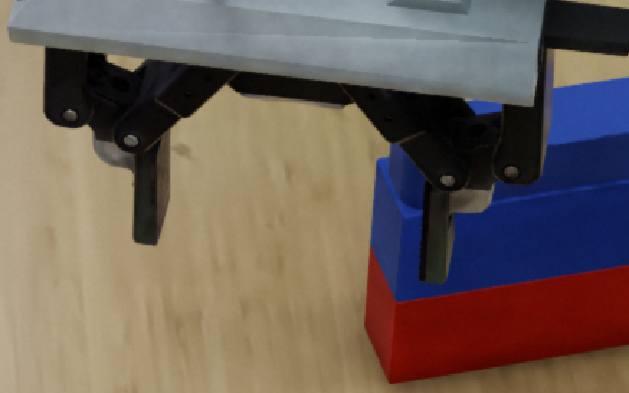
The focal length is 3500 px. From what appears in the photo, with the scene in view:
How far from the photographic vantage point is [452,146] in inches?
39.32

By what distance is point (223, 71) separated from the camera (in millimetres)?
982

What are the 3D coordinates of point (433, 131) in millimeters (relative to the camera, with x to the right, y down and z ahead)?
(34, -18, 992)

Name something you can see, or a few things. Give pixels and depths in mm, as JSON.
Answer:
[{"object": "red toy brick", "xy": [602, 313], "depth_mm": 1197}]

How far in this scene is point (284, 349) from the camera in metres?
1.20

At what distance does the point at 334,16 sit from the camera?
0.86 metres

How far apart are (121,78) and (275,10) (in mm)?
166

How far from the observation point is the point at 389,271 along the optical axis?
116.9 centimetres

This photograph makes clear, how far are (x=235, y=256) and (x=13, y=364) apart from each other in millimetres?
95

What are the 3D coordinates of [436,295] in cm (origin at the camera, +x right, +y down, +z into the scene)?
(4.1, 3.3, 117.0)

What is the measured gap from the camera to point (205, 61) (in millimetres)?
869

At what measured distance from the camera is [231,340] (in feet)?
3.95

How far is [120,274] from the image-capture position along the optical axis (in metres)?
1.23

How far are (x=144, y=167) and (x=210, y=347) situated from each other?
0.19 m
